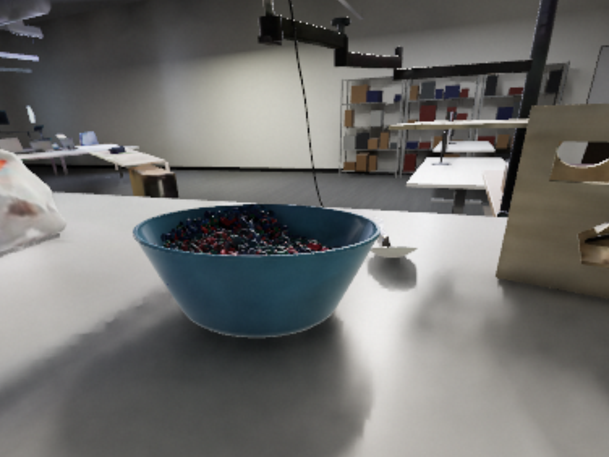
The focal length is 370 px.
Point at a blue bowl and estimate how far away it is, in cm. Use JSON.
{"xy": [235, 287], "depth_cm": 21.0}
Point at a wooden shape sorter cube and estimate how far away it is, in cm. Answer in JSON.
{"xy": [557, 247], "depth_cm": 30.3}
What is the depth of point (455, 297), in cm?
30.9
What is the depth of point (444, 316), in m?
0.28
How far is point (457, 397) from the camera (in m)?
0.20
